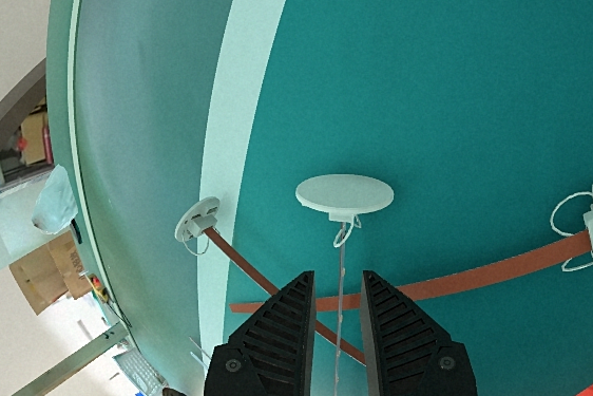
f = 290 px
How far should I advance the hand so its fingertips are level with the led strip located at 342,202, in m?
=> 0.008 meters
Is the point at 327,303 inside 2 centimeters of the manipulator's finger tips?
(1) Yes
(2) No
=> (2)
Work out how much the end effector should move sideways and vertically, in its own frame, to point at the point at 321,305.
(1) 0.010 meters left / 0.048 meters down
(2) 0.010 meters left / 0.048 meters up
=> (1)
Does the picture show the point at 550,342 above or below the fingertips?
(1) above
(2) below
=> (2)
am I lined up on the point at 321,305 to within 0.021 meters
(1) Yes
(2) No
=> (2)
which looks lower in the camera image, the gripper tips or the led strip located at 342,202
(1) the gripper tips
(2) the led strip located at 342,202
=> (1)
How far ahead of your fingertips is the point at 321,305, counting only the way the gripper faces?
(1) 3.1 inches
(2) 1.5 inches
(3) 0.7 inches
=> (2)
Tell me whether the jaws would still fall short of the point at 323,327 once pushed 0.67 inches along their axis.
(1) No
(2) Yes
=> (2)
